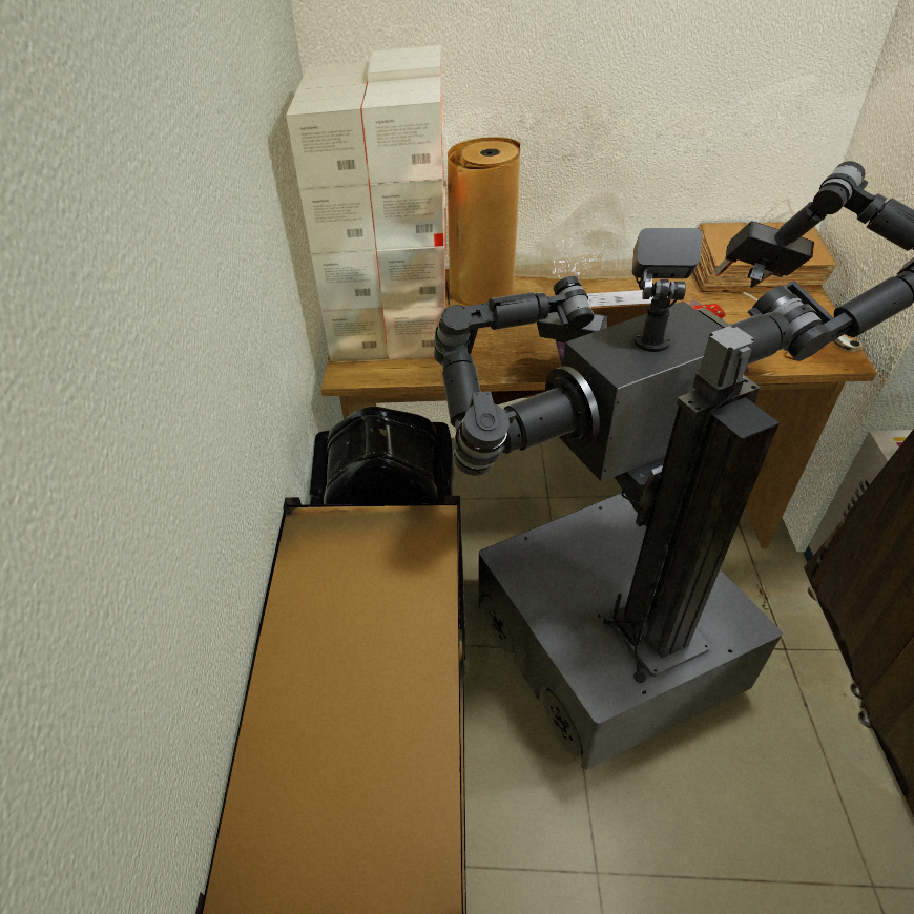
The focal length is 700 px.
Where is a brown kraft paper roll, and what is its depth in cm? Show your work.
Position in the image: (473, 256)
Opposite edges: (447, 221), (517, 221)
Span in the image = 517 - 447 = 70 px
True span: about 19.4 cm
Distance = focal length * true span / span in the image = 700 * 19.4 / 70 = 194.0 cm
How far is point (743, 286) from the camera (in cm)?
198.9
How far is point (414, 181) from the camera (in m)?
1.597
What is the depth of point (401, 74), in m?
1.592
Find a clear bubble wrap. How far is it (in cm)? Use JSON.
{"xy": [591, 248], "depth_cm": 207.7}
